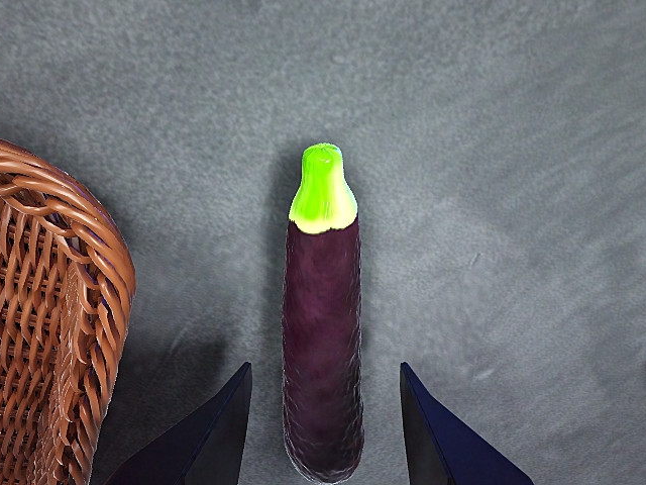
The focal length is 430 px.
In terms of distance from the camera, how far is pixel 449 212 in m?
0.184

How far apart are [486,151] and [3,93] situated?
186 mm

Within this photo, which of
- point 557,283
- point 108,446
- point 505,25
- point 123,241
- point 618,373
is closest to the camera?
point 123,241

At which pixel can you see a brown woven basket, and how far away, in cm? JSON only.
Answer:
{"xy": [97, 315], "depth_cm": 14.4}

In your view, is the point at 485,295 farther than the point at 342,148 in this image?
Yes

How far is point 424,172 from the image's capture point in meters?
0.176

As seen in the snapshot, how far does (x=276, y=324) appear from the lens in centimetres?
21.5

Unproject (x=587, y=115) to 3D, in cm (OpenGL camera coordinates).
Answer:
(10.2, 4.9, -16.3)

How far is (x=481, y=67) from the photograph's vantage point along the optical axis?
15.7 cm

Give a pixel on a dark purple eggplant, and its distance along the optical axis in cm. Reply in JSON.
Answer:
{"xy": [318, 361], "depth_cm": 17.9}

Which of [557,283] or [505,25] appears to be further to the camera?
[557,283]

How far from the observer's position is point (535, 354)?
0.218 metres

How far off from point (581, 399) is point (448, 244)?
0.128m

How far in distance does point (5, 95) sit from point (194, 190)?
0.246 ft

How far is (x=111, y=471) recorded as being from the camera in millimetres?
269

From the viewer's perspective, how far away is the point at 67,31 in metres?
0.158

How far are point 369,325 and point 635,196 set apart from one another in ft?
0.423

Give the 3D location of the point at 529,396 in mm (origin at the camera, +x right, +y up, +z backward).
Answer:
(112, -84, -232)

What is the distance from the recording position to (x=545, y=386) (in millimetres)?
228
